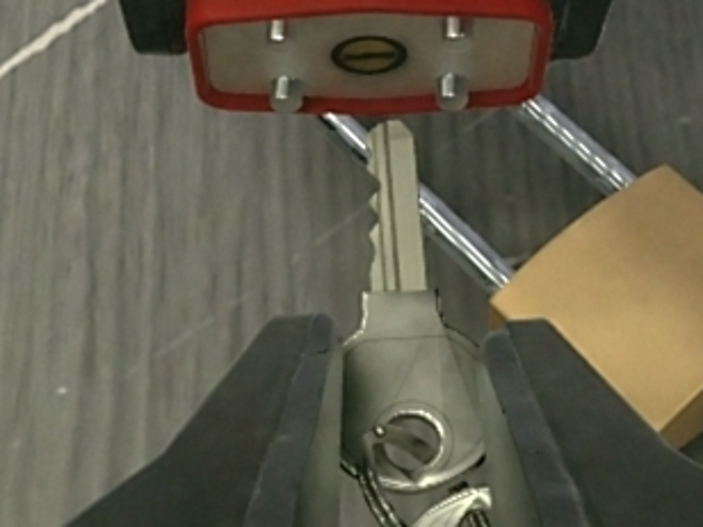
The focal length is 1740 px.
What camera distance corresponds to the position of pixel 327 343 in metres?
0.134

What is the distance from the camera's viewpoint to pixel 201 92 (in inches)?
6.54

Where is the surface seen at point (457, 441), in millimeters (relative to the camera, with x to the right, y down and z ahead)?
(9, 15, 144)

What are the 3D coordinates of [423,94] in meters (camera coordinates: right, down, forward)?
(0.007, -0.017, 0.170)

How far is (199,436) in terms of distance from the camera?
110mm

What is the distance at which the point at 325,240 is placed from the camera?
8.89 inches

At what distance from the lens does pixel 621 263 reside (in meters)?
0.205

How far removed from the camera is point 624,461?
104 mm

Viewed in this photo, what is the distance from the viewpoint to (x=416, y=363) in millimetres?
147

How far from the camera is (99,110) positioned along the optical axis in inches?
9.43

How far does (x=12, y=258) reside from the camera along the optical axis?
228 millimetres

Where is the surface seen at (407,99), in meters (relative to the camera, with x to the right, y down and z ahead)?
(0.005, -0.016, 0.170)

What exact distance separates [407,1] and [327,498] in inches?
1.89
